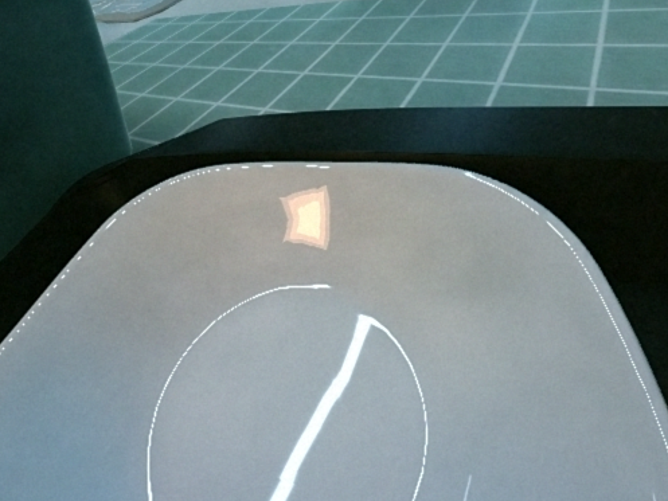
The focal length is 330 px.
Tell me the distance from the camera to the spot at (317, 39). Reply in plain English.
That's 25.4 centimeters.

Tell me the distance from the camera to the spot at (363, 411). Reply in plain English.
The spot at (363, 411) sits about 7.9 centimeters away.

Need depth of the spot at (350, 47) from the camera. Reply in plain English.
It's roughly 23.5 centimeters from the lens.

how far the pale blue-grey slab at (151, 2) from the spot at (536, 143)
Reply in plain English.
They're about 49.9 centimeters apart.

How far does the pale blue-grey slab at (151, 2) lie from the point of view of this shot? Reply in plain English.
Maybe 38.9 centimeters.

